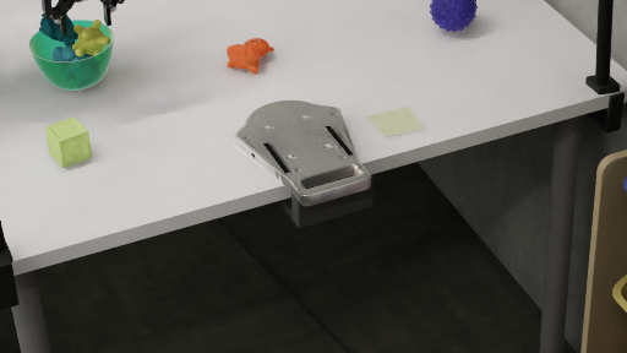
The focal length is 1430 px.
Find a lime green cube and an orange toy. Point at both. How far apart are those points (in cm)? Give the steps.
Lime green cube: at (59, 139), depth: about 233.2 cm
Orange toy: at (240, 56), depth: about 256.6 cm
Difference across the image: about 32.3 cm
Depth difference = 256.6 - 233.2 = 23.4 cm
Straight-line distance = sqrt(difference across the image^2 + depth difference^2) = sqrt(32.3^2 + 23.4^2) = 39.9 cm
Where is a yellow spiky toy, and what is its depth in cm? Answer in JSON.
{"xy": [97, 41], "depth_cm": 250.5}
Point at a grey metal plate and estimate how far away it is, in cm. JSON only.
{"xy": [321, 177], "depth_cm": 228.2}
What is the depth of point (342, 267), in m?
3.289
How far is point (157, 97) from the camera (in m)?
2.527
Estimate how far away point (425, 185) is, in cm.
353.9
